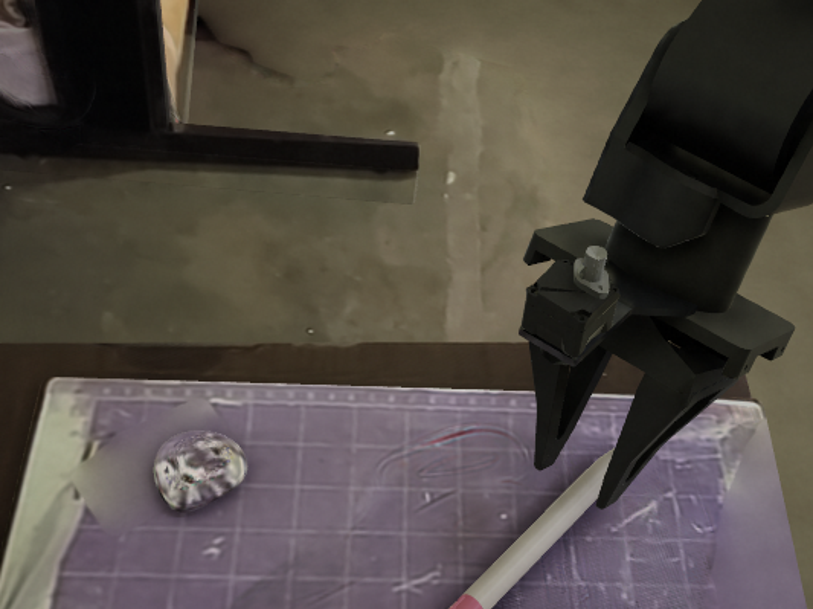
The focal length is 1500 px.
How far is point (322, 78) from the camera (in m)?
2.193
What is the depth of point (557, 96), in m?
2.207
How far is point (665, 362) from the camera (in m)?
0.587
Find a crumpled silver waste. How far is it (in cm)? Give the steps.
Position in the image: (203, 470)
Opposite edges: (157, 487), (239, 446)
Apparent size = √((239 - 157)² + (487 - 446)²) = 92 px
Real size ≈ 4.2 cm
Distance from the camera = focal length × real size / apparent size = 1500 × 4.2 / 92 = 68.5 cm
